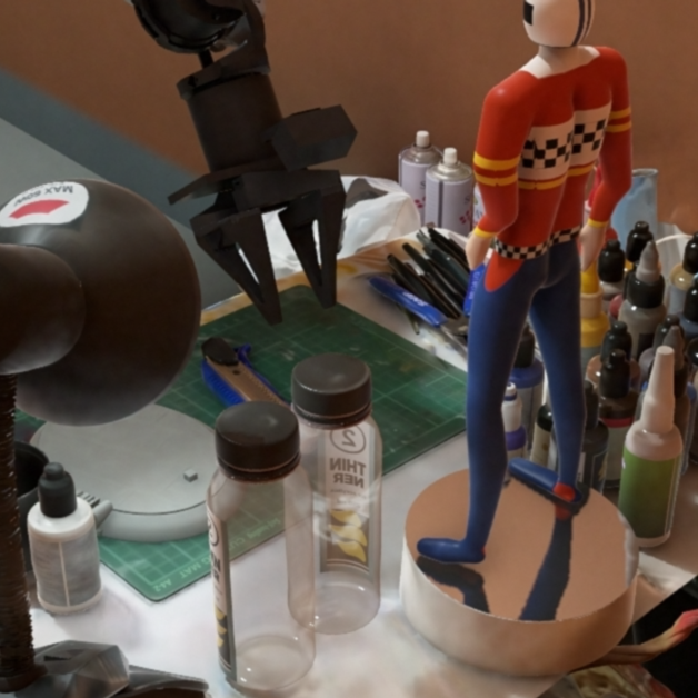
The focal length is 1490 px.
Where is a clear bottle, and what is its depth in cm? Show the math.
Location: (257, 560)
Edge pixels: (211, 573), (314, 570)
Span in pixels = sqrt((314 - 211)**2 + (573 - 570)**2) = 103 px
Actual span ~ 5.1 cm
Depth = focal length * actual span / span in pixels = 1490 * 5.1 / 103 = 73.8 cm
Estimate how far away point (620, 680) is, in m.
1.664
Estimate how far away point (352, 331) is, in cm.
106.5
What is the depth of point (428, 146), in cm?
209.6
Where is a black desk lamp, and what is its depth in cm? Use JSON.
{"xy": [89, 320], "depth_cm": 62.3}
